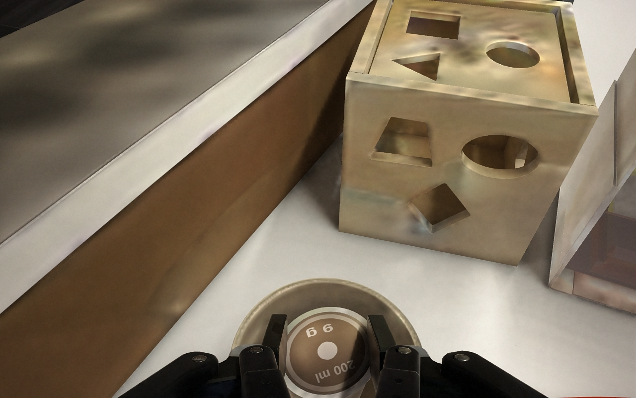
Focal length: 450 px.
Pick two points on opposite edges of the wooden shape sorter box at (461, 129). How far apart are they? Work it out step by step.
Physical size: about 14.1 cm
Edges: (343, 123), (587, 136)
Apparent size = sqrt((587 - 343)^2 + (136 - 123)^2) = 244 px
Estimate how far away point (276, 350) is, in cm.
16.7
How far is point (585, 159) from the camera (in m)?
0.337
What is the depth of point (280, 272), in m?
0.344
